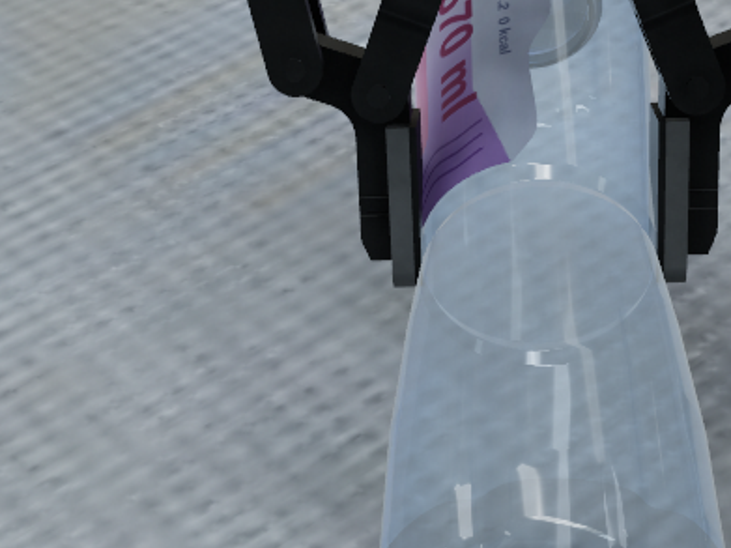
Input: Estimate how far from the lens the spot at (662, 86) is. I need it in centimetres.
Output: Around 36.3 cm
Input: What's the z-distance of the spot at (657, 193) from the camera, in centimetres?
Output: Around 36.3 cm
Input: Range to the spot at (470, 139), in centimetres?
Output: Around 37.1 cm
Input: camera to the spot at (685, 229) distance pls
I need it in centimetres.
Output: Around 36.3 cm
